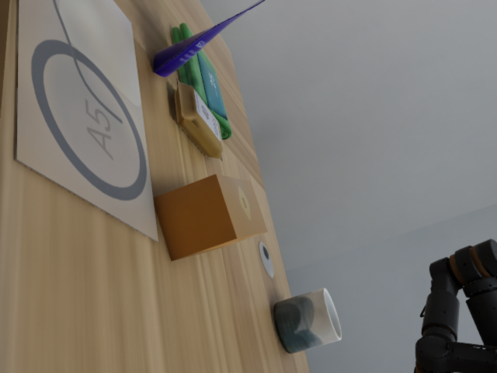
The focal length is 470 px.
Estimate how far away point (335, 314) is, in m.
0.84
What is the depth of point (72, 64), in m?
0.45
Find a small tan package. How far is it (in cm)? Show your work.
Pixel: (202, 130)
Opposite edges: (175, 91), (221, 154)
Span in pixels = √((221 - 175)² + (154 - 91)²) = 78 px
Physical span ≈ 12.0 cm
Distance from the camera = focal length · physical span / span in pixels = 470 · 12.0 / 78 = 72.3 cm
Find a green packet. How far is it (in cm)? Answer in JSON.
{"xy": [209, 79], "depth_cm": 82.7}
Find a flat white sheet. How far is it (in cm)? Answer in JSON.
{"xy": [88, 72], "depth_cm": 48.0}
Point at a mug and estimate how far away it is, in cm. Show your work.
Pixel: (307, 329)
Opposite edges: (298, 295), (314, 348)
Span in pixels = √((314 - 298)² + (348 - 295)²) = 55 px
Physical span ≈ 8.9 cm
Distance from the camera = focal length · physical span / span in pixels = 470 · 8.9 / 55 = 76.1 cm
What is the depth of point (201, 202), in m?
0.51
